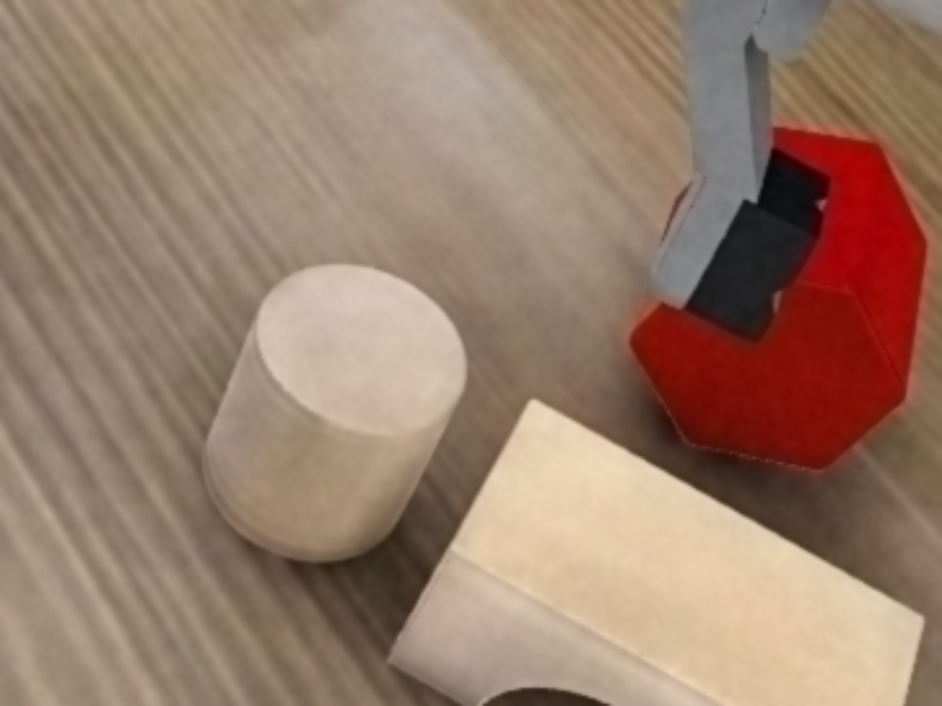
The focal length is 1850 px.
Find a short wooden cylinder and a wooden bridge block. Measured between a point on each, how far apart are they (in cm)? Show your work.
Short wooden cylinder: pixel (356, 437), depth ≈ 23.4 cm
Wooden bridge block: pixel (629, 538), depth ≈ 23.9 cm
Gap across the image ≈ 3.7 cm
Depth gap = 23.9 − 23.4 = 0.5 cm
Total distance = √(gap across the image² + depth gap²) = √(3.7² + 0.5²) = 3.7 cm
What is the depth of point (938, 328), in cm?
34.1
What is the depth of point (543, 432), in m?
0.247
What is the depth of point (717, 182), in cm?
20.6
